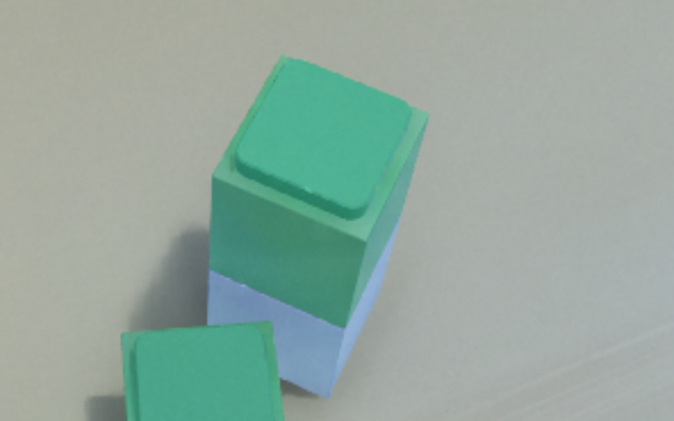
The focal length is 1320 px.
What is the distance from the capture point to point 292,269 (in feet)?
0.86

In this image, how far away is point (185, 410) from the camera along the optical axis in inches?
10.14

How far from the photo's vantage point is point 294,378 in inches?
12.05

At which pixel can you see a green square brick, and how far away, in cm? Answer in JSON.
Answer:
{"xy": [203, 383], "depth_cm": 26.1}

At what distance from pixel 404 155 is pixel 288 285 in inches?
1.51

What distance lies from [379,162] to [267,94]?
0.083 feet

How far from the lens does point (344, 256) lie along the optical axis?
24.9cm

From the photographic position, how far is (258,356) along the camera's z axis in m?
0.27

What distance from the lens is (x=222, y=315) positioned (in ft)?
0.97

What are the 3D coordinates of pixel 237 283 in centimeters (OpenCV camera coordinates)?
(-2.1, 1.5, 27.8)

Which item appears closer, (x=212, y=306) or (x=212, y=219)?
(x=212, y=219)

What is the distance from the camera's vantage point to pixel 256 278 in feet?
0.89

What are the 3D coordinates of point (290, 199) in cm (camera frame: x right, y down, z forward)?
(-0.9, -0.2, 24.4)

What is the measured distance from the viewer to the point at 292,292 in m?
0.27

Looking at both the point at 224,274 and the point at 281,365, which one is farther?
the point at 281,365

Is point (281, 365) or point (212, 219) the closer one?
point (212, 219)

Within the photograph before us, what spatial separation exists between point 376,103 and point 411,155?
0.01m
